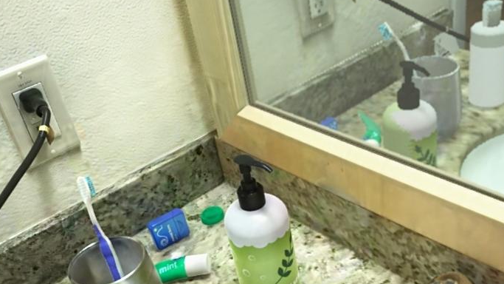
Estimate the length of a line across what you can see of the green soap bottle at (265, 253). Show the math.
Physical span ≈ 6.5 cm
Edge pixels: (233, 261), (294, 247)
Span in pixels = sqrt((294 - 233)^2 + (261 - 247)^2) = 63 px
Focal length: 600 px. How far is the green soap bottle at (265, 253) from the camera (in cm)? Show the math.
Depth = focal length * physical span / span in pixels = 600 * 6.5 / 63 = 61.9 cm
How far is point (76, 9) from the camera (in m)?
0.672
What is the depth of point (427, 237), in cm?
60.2
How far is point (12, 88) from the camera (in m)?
0.649
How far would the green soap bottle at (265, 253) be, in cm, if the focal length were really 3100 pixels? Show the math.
Depth = focal length * physical span / span in pixels = 3100 * 6.5 / 63 = 319.8 cm
